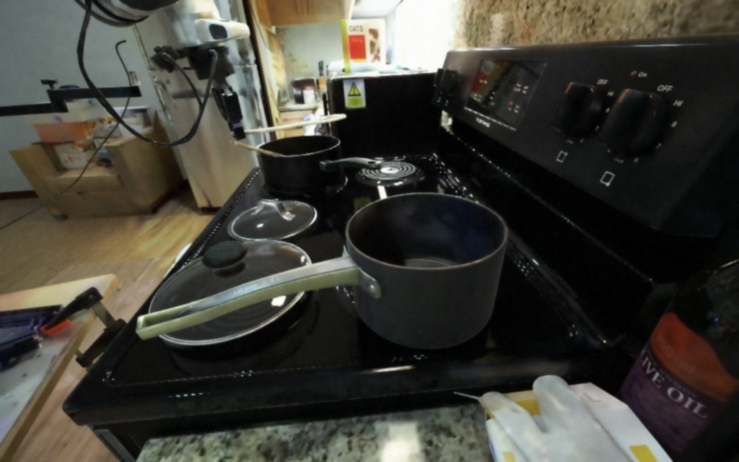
Q: Which is farther out, the black saucepan at (322, 163) or the stove knob at (576, 114)?
A: the black saucepan
Q: need distance the dark grey pot at (392, 269) to the glass pot lid at (284, 215)
Roughly is fine.
A: 0.38 metres
Q: Let me know whether the glass pot lid at (284, 215) is farther from the camera than 0.8 metres. (Y/N)
A: N
